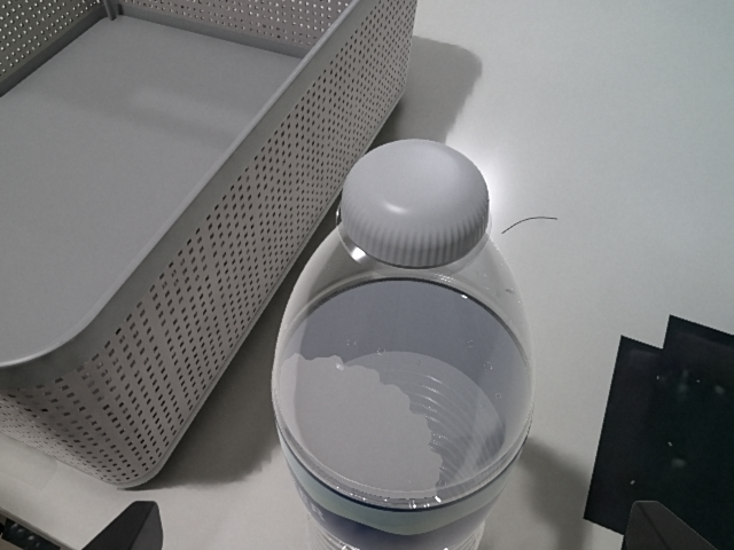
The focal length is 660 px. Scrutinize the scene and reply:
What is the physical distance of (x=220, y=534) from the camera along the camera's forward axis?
10.82 inches

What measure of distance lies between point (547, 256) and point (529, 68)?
0.18m

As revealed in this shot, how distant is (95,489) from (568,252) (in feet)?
0.89

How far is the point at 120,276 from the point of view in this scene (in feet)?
0.66

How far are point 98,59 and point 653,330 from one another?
16.72 inches

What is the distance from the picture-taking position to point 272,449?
29.8 cm

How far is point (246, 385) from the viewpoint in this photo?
319 millimetres

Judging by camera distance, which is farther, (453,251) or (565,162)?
(565,162)

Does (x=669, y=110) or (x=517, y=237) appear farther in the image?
(x=669, y=110)

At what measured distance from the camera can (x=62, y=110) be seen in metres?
0.45

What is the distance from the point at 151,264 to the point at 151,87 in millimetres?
298

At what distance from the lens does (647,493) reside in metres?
0.28

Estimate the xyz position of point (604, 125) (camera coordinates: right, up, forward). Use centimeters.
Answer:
(16.0, 10.1, 44.2)

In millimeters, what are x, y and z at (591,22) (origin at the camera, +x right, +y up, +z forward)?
(179, 202, 523)

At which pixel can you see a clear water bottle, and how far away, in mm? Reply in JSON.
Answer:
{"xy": [362, 385], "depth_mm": 125}

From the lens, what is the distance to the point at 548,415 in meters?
0.31

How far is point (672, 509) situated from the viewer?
0.28 meters

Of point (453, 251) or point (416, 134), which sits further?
point (416, 134)
